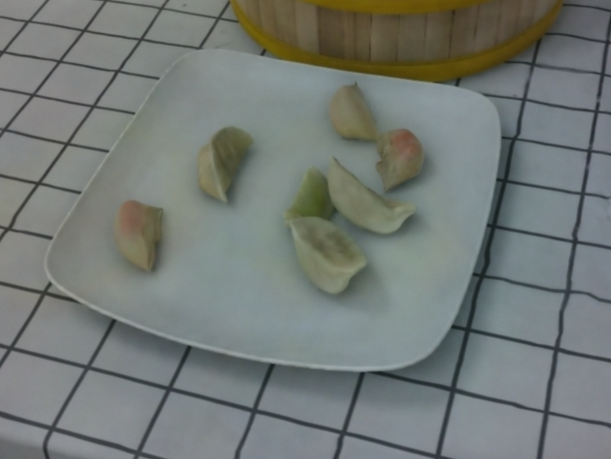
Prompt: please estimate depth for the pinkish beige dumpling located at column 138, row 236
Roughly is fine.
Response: approximately 21 in

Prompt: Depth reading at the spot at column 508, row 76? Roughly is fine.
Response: approximately 25 in

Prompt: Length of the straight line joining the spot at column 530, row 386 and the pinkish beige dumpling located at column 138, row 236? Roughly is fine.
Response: approximately 9 in

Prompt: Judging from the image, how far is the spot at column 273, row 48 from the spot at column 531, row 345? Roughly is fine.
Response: approximately 12 in

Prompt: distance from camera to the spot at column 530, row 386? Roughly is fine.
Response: approximately 19 in

